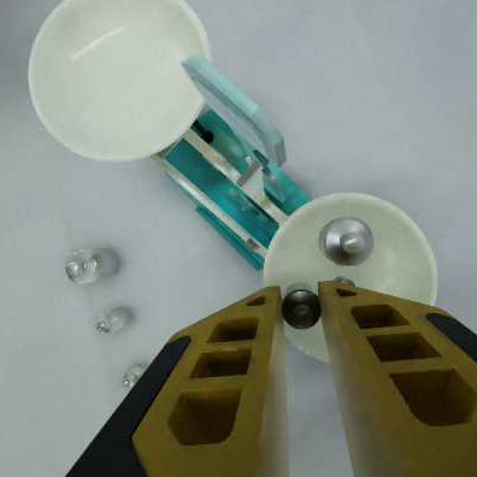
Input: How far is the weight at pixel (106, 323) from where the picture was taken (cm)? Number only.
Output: 18.0
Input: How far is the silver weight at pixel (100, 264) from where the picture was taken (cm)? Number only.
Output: 18.2
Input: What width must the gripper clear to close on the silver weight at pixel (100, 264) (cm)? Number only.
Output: 2.2
